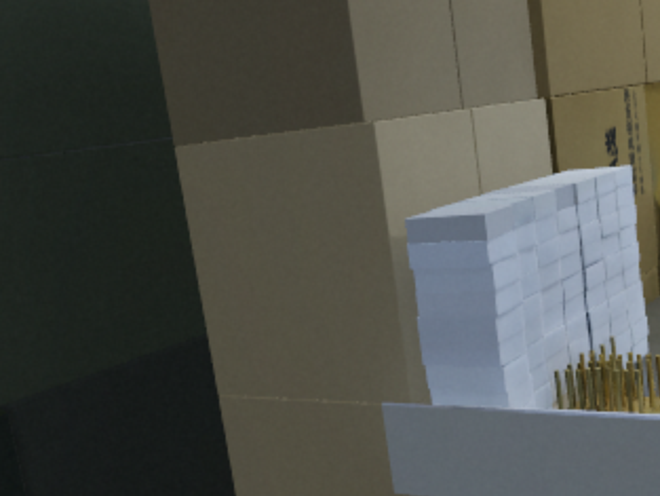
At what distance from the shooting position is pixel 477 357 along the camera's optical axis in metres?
1.624

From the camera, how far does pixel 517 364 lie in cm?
163.9

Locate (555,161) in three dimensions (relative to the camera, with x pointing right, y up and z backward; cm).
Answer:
(49.4, 19.0, -222.3)

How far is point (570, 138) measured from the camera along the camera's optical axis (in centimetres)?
227.7

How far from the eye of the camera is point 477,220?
1577 mm

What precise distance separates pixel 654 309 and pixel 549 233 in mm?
933

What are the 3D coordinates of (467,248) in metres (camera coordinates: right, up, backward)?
(0.215, 0.000, -1.595)

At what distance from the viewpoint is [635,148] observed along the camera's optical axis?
2.595 metres

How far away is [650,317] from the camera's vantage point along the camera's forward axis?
2.496 metres

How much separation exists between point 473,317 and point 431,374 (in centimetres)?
13.6

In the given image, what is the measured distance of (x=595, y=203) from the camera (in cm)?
195.3

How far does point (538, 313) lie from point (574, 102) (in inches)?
28.94

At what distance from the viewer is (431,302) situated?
166.4cm

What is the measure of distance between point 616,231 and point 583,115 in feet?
1.335
